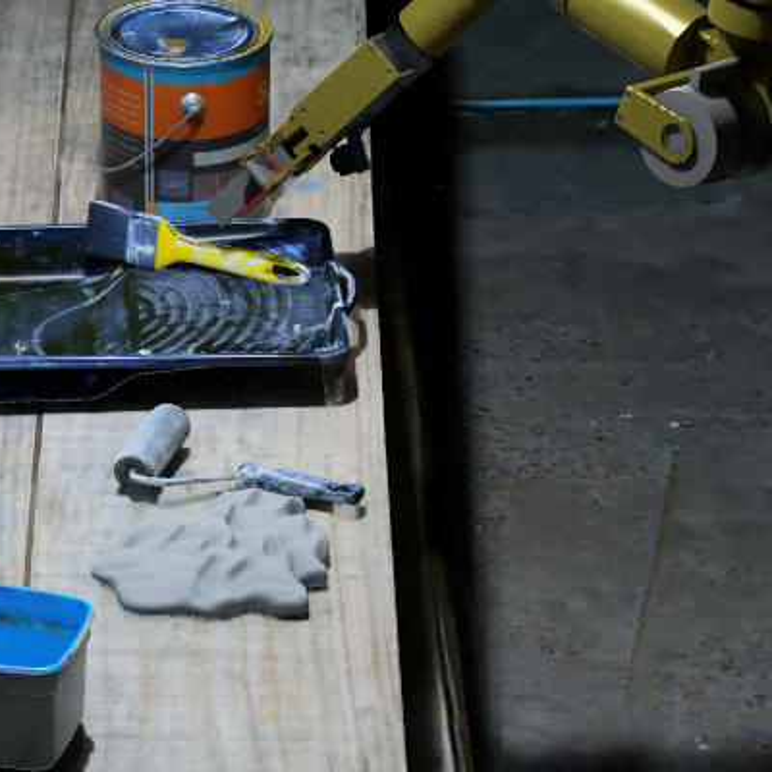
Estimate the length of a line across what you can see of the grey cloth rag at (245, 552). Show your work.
Physical size ≈ 17.0 cm
Endpoints: (106, 556), (329, 550)
Size in pixels = √((329 − 106)² + (556 − 550)²) = 223 px
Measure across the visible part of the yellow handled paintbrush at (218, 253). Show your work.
Physical size ≈ 20.2 cm
Endpoints: (86, 227), (310, 272)
Size in pixels = √((310 − 86)² + (272 − 227)²) = 228 px
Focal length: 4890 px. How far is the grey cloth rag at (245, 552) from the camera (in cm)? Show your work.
Distance = focal length × physical size / size in pixels = 4890 × 17.0 / 223 = 372.8 cm
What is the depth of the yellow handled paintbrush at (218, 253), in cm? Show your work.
Distance = focal length × physical size / size in pixels = 4890 × 20.2 / 228 = 433.2 cm
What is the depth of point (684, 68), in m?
3.784
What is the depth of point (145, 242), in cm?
410.4
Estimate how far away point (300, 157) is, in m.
3.996
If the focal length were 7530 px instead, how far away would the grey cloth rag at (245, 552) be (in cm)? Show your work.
Distance = focal length × physical size / size in pixels = 7530 × 17.0 / 223 = 574.0 cm
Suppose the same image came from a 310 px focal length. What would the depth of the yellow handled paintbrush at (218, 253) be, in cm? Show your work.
Distance = focal length × physical size / size in pixels = 310 × 20.2 / 228 = 27.5 cm
